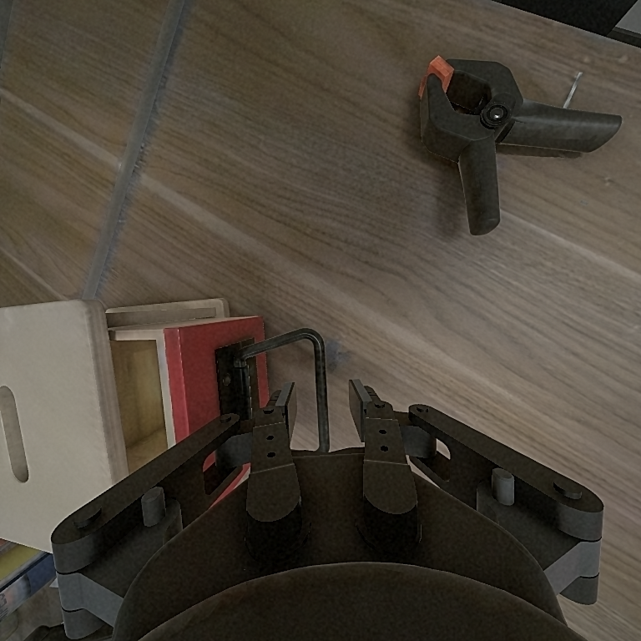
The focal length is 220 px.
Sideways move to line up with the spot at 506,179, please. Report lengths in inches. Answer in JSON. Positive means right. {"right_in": 5.0}
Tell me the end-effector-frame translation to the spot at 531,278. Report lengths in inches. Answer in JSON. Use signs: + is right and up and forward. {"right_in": 5.8, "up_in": 3.1, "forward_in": 0.5}
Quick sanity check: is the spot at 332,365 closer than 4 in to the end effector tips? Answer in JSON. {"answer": true}
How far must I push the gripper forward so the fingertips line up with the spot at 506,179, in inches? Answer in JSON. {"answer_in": 0.7}
